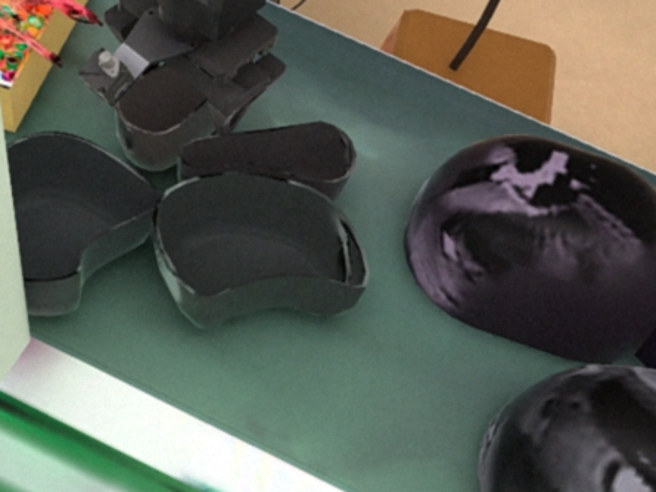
What distance is point (451,267) from the camera at? (in centimeters)
Answer:
76.4 centimetres
Please give distance of the black domed cover located at (532,277) from the black open housing located at (298,257). (in centimeters)
Answer:
18.0 centimetres
Need depth of point (488,422) from the camera. (in centimeters)
Answer:
75.3 centimetres
Depth of the black open housing located at (298,257) from the viewer? (in centimeters)
Answer:
79.3 centimetres
Camera-to-point (98,209) range? (in centimeters)
Answer:
77.7 centimetres
If I'm looking through this camera, how far away is the black domed cover located at (532,277)? (in centimeters)
Answer:
74.2 centimetres
Tell me how far into the scene point (295,243) sits, measured from the camera. (in centimeters)
Answer:
79.4 centimetres
point (363,202) further from lens than point (220,414)
Answer yes or no.
Answer:
Yes
